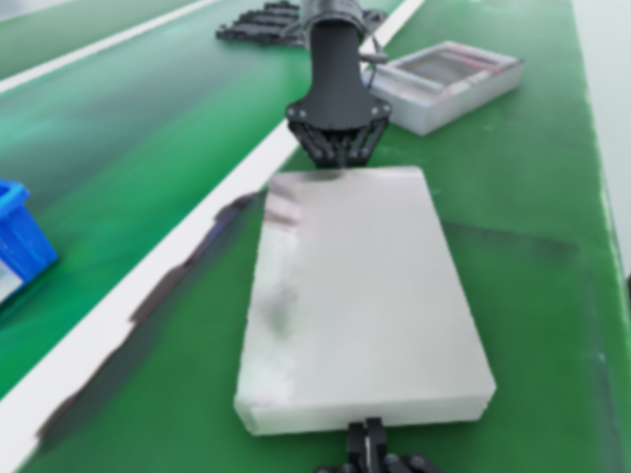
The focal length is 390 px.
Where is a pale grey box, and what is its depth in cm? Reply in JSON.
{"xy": [364, 246], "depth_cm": 24.3}
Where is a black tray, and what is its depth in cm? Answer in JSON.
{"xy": [288, 32], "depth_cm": 67.4}
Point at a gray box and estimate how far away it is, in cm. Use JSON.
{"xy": [439, 97], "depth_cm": 42.0}
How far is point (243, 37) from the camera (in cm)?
66.6
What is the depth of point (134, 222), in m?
0.331
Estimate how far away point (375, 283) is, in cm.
22.1
